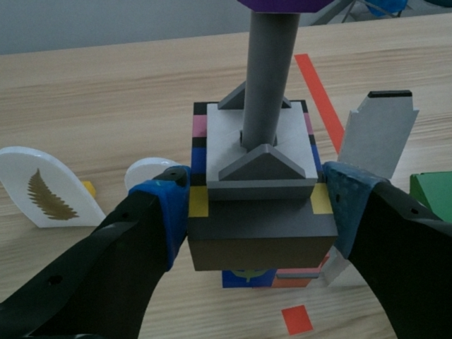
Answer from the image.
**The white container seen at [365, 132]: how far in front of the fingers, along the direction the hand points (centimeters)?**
9.6 cm

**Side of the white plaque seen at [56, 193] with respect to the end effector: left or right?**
left

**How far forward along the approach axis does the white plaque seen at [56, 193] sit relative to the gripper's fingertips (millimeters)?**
104 mm

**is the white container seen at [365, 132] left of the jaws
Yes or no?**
no

